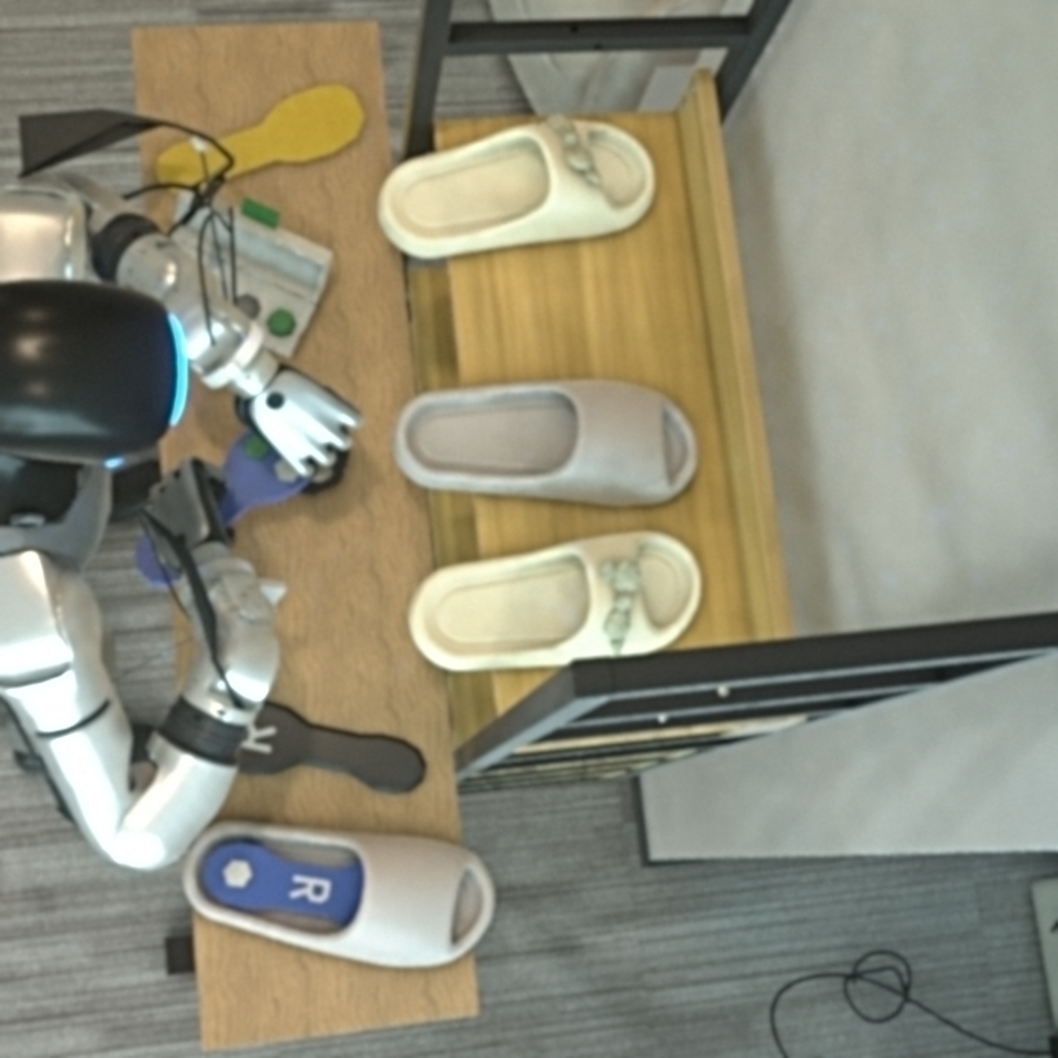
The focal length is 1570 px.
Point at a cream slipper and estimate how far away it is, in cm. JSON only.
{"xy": [514, 168], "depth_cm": 143.3}
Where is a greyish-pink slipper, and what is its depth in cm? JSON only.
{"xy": [656, 441], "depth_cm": 136.6}
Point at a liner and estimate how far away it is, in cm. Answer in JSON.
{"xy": [331, 123], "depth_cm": 153.5}
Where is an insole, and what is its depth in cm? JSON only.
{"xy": [328, 891], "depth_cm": 135.2}
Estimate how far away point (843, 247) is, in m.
1.265
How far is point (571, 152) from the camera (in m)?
1.377
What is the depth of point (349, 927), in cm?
132.4
